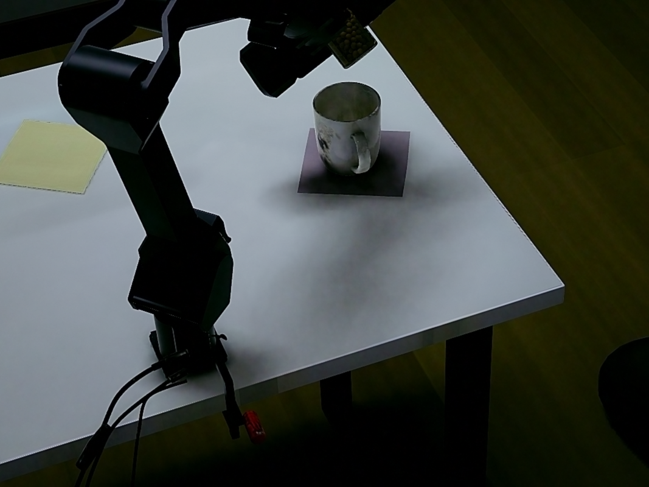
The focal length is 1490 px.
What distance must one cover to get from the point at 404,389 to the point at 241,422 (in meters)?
1.017

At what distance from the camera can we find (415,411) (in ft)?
7.874

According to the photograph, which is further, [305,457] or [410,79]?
[410,79]

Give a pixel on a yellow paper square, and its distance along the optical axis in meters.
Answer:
(55,159), 1.744 meters

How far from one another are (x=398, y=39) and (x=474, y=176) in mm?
1530

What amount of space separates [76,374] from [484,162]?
150.7cm

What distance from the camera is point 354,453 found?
2.340m

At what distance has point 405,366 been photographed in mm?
2473

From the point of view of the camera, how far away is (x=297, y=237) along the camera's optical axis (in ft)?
5.338

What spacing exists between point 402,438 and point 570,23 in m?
1.217

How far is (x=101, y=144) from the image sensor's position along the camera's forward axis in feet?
5.781

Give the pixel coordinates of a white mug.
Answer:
(344,115)

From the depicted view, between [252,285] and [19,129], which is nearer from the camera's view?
[252,285]

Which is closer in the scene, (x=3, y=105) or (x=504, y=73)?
(x=3, y=105)

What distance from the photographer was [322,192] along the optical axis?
5.513 feet

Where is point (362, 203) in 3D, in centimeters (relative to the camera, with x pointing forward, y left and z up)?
(166.5, -4.2, 4.5)

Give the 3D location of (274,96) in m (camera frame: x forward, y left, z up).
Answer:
(1.602, 0.054, 0.158)

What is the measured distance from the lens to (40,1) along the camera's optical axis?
3148 mm

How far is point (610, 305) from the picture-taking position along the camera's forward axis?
2558mm
